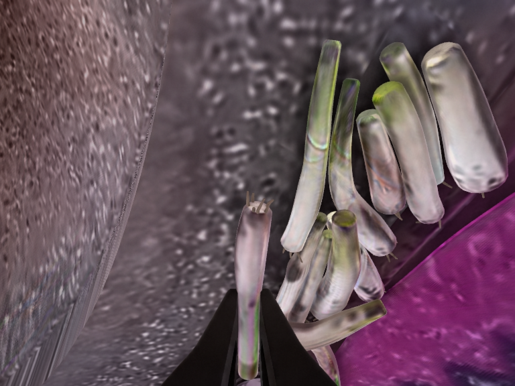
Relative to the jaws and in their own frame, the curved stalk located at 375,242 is 4.9 centimeters right, 1.1 centimeters up and 1.9 centimeters forward.
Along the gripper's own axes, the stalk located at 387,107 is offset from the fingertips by 4.1 centimeters right, 6.3 centimeters up and 1.1 centimeters forward.
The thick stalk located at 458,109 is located 9.0 centimeters from the end effector's fingertips.
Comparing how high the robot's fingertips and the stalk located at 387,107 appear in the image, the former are lower.
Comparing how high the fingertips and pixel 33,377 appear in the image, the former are higher.
